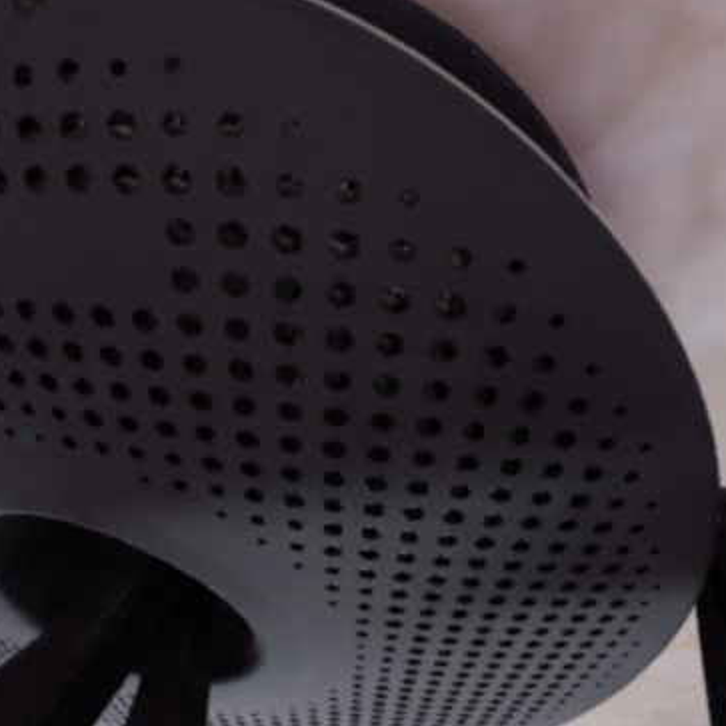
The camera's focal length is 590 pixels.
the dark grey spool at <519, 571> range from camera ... 71 mm
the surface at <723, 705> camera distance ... 76 mm
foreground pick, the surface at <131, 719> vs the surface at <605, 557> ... The surface at <605, 557>
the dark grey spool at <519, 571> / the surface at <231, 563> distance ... 38 mm
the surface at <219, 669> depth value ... 107 mm
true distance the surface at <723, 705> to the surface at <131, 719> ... 105 mm
